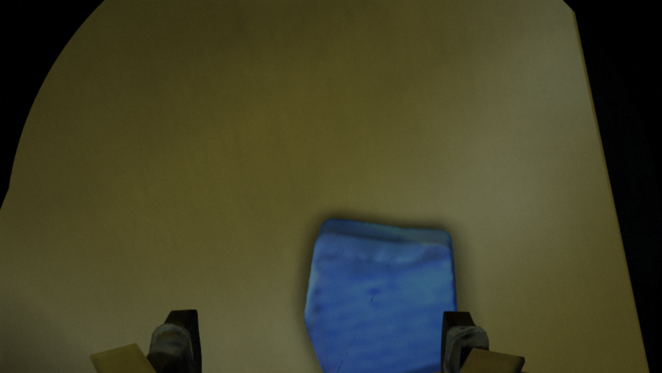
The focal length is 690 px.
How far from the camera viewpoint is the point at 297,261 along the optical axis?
0.278 meters

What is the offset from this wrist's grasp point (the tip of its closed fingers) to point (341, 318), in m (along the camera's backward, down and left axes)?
(-0.081, 0.011, -0.007)

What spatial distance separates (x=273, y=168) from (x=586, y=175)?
12.5 centimetres

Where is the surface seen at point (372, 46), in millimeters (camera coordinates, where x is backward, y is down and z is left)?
(-258, -52, -16)

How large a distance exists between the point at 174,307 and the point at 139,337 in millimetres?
20

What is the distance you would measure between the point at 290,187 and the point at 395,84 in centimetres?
5.7

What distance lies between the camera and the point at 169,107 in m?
0.260

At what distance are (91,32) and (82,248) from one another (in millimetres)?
84

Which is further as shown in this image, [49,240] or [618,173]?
[618,173]

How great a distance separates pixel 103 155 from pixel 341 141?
0.091 meters

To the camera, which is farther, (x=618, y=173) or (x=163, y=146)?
(x=618, y=173)

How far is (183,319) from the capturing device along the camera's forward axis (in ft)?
0.569

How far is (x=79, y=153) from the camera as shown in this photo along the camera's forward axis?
26.3cm

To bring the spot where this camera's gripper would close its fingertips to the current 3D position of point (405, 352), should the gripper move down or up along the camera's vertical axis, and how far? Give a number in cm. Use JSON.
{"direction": "down", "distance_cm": 2.5}

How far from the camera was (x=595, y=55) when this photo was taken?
0.912m

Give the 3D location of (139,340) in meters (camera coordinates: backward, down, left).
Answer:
(-0.283, 0.063, 0.079)

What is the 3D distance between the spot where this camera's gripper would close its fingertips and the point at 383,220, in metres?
0.092

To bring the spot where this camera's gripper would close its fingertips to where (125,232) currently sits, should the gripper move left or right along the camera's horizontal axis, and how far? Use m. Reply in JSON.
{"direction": "left", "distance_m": 0.078}

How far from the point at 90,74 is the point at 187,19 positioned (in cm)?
4.2

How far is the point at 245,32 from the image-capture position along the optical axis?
0.255 m

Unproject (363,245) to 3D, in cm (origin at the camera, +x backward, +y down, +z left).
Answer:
(-26.4, 2.3, -1.2)

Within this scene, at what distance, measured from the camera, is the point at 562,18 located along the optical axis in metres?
0.259

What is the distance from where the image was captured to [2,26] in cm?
1.6

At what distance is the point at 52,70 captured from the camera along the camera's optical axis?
0.254m

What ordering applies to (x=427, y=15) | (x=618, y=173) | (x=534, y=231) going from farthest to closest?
(x=618, y=173) > (x=534, y=231) > (x=427, y=15)

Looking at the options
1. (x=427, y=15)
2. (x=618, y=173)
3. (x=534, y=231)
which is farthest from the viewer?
(x=618, y=173)
